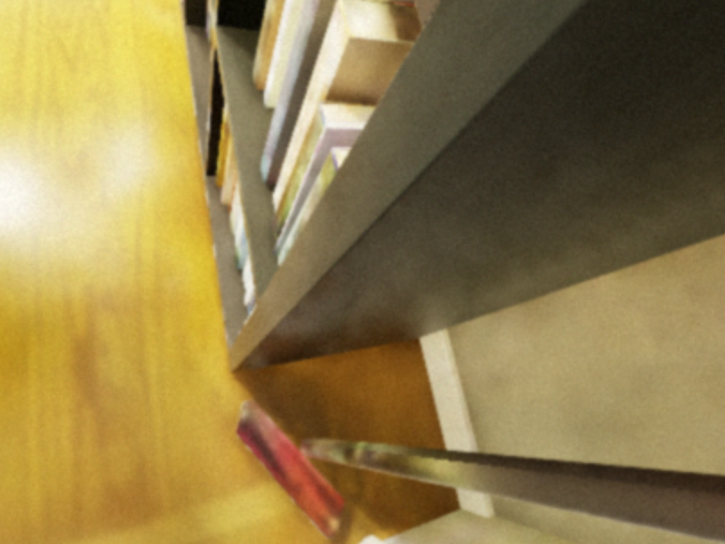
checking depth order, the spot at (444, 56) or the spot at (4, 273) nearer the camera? the spot at (444, 56)
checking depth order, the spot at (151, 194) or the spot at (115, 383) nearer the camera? the spot at (115, 383)
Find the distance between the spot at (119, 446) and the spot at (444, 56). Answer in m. 0.762 m
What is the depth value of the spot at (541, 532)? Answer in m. 0.657 m
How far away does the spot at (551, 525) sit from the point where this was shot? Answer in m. 0.639 m
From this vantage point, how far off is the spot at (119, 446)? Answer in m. 0.666 m
